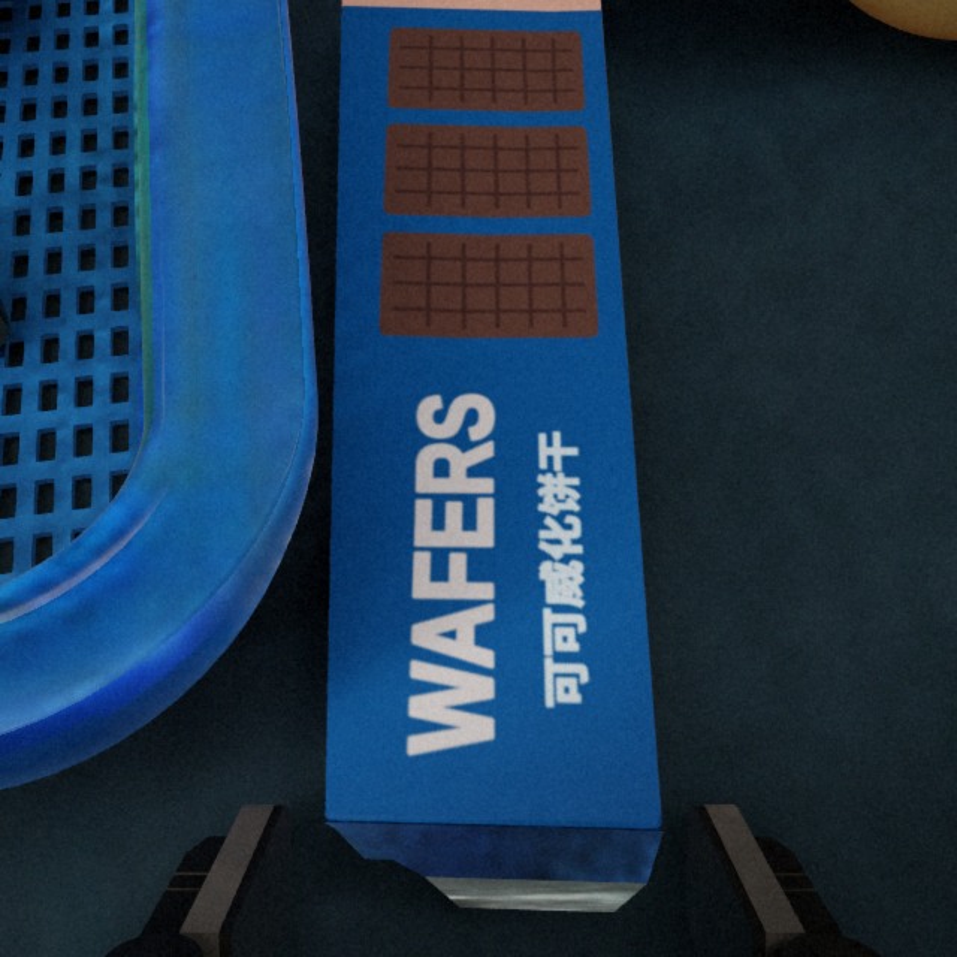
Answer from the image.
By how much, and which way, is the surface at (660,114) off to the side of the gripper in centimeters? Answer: 4.4 cm right
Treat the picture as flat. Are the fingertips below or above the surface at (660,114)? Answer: below
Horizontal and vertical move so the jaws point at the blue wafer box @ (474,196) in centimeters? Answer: 0.2 cm left / 10.9 cm up
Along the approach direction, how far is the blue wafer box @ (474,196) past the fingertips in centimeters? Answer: 3.3 cm
